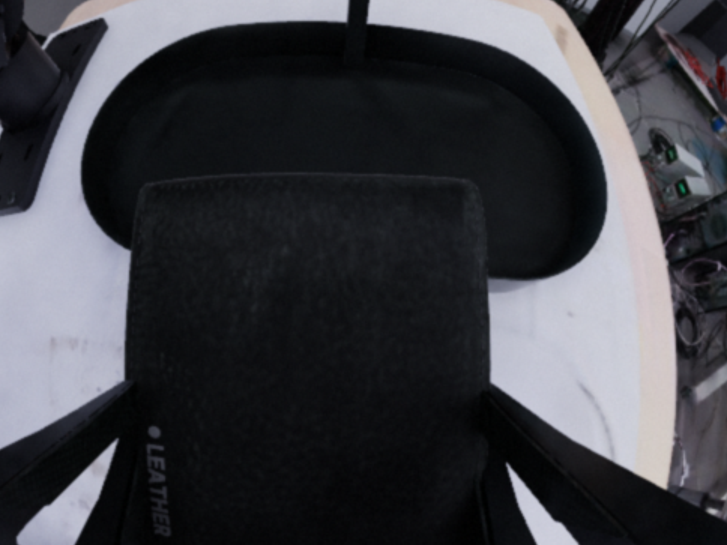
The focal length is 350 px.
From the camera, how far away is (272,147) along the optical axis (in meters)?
0.182

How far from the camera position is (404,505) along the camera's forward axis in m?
0.071

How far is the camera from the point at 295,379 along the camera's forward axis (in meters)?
0.077

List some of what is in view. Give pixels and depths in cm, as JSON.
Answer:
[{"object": "black wallet", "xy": [292, 365], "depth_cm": 7.8}]

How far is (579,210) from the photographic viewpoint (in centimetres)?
19.4

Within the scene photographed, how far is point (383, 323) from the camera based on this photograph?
0.081 metres

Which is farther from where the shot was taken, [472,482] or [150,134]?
[150,134]

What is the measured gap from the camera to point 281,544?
0.067 metres

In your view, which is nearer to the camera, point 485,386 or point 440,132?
point 485,386

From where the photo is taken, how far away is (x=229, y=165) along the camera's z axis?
17.7cm

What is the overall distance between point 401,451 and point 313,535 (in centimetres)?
3.1

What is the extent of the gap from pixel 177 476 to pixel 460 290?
0.085m

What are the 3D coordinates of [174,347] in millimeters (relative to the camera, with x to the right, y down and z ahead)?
(-46, 18, 76)

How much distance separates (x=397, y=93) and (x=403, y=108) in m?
0.013

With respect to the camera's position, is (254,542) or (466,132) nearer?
(254,542)

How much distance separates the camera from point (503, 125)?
203mm

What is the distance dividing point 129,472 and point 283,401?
0.149 ft

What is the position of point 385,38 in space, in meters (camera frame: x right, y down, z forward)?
(0.017, -0.146, 0.188)
